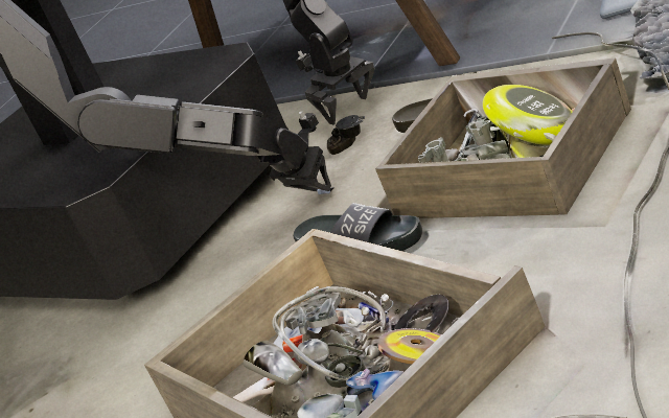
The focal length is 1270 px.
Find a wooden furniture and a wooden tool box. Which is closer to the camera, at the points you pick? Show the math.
Wooden furniture: pixel (430, 25), depth: about 272.4 cm
Wooden tool box: pixel (540, 193), depth: about 208.2 cm
Comparison: 208.2 < 272.4
Answer: wooden tool box
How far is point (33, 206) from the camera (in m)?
2.294
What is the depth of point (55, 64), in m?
2.225
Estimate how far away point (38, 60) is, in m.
2.200
